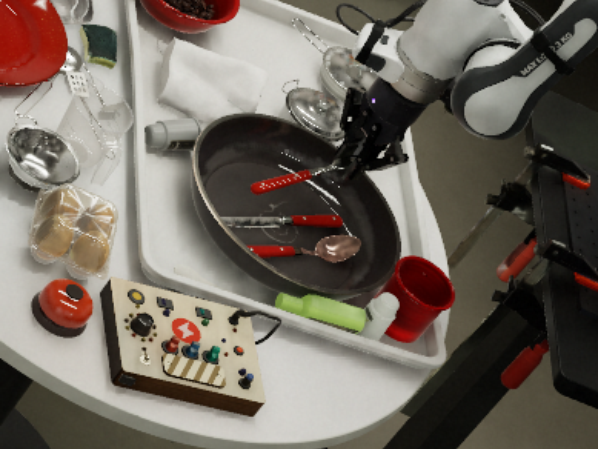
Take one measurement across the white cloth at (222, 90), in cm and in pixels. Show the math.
Actual span ≈ 13.7 cm
Endpoints: (161, 70), (258, 102)
Span in pixels = √((258 - 161)² + (102 - 70)²) = 102 px
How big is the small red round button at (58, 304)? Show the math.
Actual span ≈ 7.2 cm
Endpoints: (35, 293), (87, 319)
Span in pixels = √((87 - 35)² + (319 - 293)²) = 58 px
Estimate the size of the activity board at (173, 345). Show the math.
Actual span ≈ 20.0 cm
Endpoints: (104, 328), (259, 367)
Span in pixels = √((259 - 104)² + (367 - 328)²) = 160 px
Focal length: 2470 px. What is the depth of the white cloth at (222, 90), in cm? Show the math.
Distance = focal length · actual span / span in pixels = 2470 · 13.7 / 102 = 331.8 cm
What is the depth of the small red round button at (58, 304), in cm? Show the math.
Distance = focal length · actual span / span in pixels = 2470 · 7.2 / 58 = 306.6 cm
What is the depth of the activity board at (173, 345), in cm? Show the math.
Distance = focal length · actual span / span in pixels = 2470 · 20.0 / 160 = 308.8 cm
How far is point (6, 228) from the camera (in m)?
2.988
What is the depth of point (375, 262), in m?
3.306
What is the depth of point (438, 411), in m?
3.579
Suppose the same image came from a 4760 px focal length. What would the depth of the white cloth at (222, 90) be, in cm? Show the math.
Distance = focal length · actual span / span in pixels = 4760 · 13.7 / 102 = 639.3 cm
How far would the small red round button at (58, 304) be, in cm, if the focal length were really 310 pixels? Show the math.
Distance = focal length · actual span / span in pixels = 310 · 7.2 / 58 = 38.5 cm
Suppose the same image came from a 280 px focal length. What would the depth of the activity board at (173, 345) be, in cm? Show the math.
Distance = focal length · actual span / span in pixels = 280 · 20.0 / 160 = 35.0 cm
